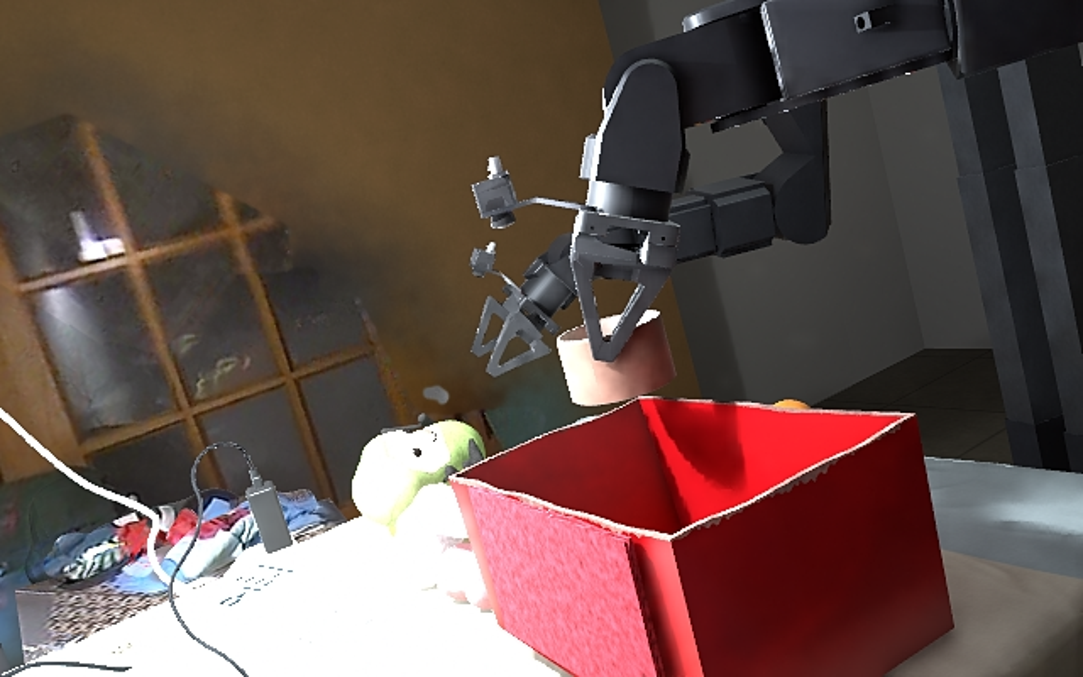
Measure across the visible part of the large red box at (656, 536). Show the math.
Real size ≈ 29.5 cm
Edges: (469, 536), (937, 536)
Size in the image = 937 − 469 = 468 px
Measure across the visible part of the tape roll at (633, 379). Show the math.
Real size ≈ 7.6 cm
Edges: (565, 372), (668, 346)
Size in the image = √((668 − 565)² + (372 − 346)²) = 106 px
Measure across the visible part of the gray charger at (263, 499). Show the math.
Real size ≈ 8.5 cm
Edges: (253, 468), (280, 550)
Size in the image = √((280 − 253)² + (550 − 468)²) = 86 px
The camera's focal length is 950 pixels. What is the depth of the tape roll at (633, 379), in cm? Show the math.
Distance from the camera = focal length × real size / size in the image = 950 × 7.6 / 106 = 68.1 cm
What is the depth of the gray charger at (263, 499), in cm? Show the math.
Distance from the camera = focal length × real size / size in the image = 950 × 8.5 / 86 = 93.9 cm
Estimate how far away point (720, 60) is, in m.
0.600
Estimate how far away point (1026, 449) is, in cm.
117.4
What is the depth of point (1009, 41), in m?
0.566
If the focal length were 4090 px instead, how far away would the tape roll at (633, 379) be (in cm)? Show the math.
Distance from the camera = focal length × real size / size in the image = 4090 × 7.6 / 106 = 293.2 cm
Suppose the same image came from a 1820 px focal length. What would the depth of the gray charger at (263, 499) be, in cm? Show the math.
Distance from the camera = focal length × real size / size in the image = 1820 × 8.5 / 86 = 179.9 cm
